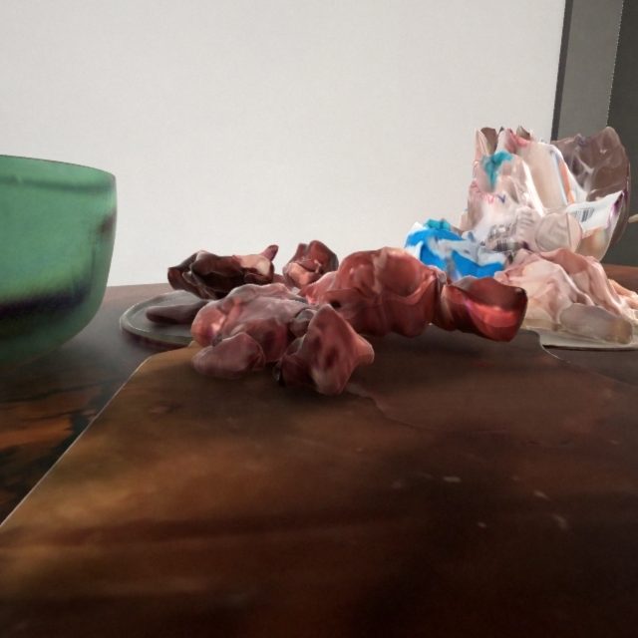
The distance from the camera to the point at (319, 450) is 16.1 cm.
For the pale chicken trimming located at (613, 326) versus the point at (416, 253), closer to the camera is the pale chicken trimming located at (613, 326).
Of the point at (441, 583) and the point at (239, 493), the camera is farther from the point at (239, 493).
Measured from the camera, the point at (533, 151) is 43.1 cm away.
